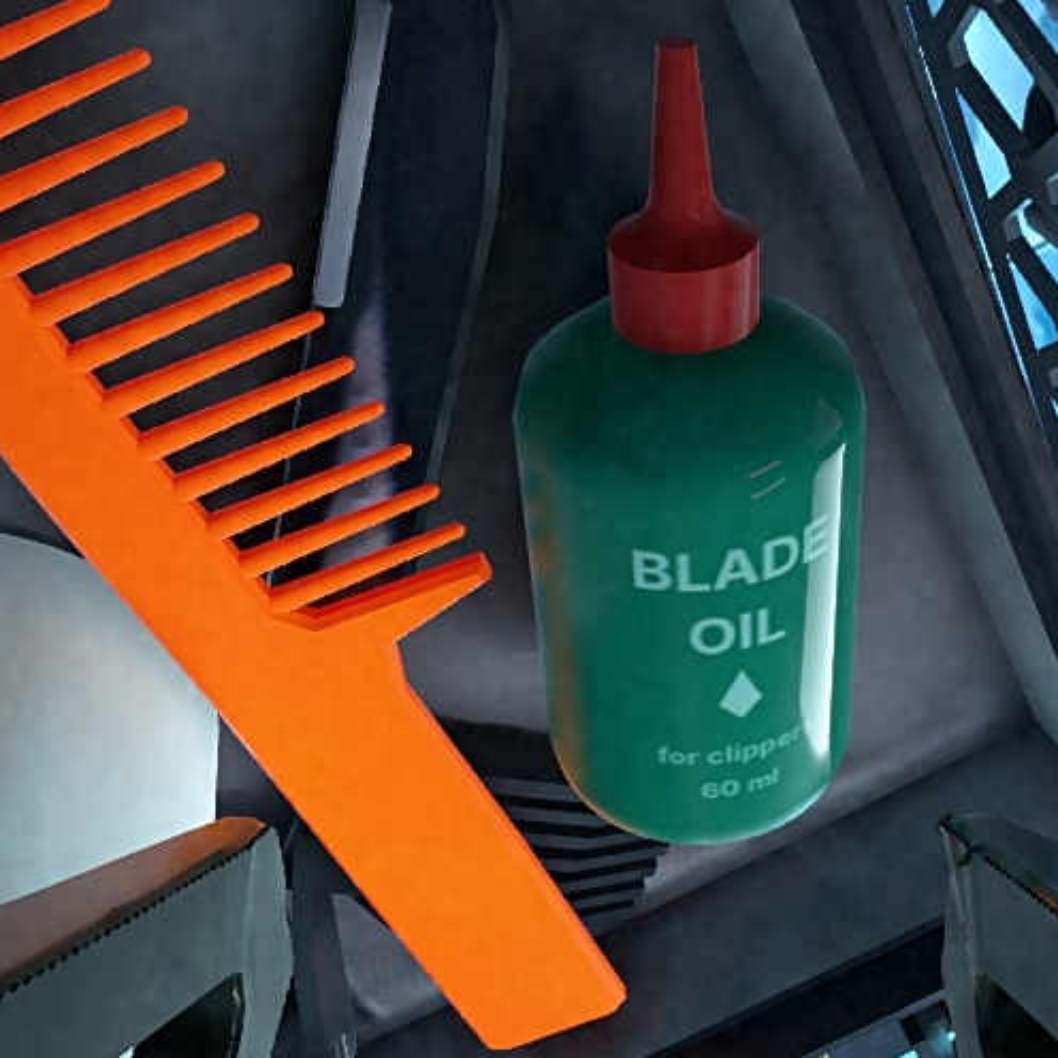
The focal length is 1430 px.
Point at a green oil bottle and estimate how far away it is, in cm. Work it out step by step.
Pixel: (717, 655)
Opposite edges: (531, 575), (859, 562)
Size in pixels = sqrt((859 - 531)**2 + (575 - 562)**2) = 328 px
Actual size ~ 4.0 cm
Depth = focal length * actual size / size in pixels = 1430 * 4.0 / 328 = 17.4 cm
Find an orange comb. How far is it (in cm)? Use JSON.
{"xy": [412, 847], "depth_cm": 20.7}
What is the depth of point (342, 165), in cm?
15.7
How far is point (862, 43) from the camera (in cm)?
14.2
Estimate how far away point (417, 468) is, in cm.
18.2
